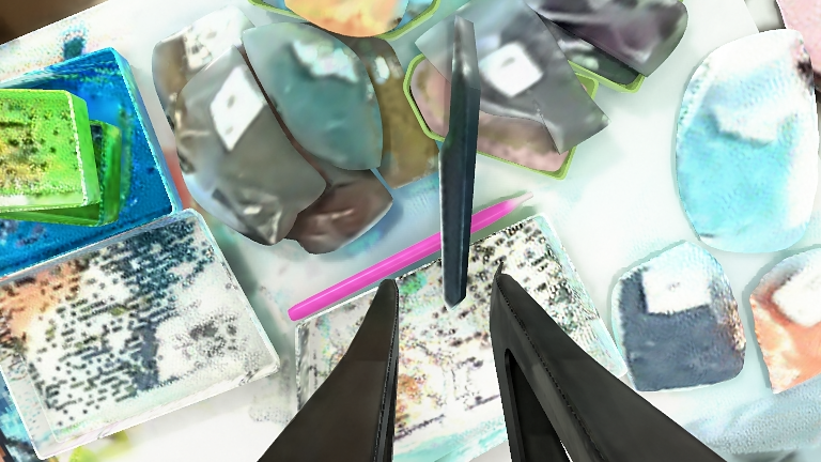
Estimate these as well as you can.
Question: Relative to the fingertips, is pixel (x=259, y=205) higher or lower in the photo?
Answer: Pixel (x=259, y=205) is higher in the photo.

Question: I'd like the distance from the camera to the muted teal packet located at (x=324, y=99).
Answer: Around 15.9 centimeters.

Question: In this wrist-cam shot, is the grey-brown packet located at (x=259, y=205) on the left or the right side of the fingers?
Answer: The answer is left.

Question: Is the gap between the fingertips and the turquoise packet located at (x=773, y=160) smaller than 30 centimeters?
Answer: yep

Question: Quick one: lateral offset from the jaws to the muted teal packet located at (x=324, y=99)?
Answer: Maybe 4.5 centimeters left.

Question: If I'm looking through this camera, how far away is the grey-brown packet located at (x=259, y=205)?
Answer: Roughly 16.4 centimeters from the viewpoint.

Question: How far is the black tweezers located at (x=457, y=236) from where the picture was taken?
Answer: 15.4 centimeters.

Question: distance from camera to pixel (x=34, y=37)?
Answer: Around 16.9 centimeters.

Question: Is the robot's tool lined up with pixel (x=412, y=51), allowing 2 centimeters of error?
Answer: nope

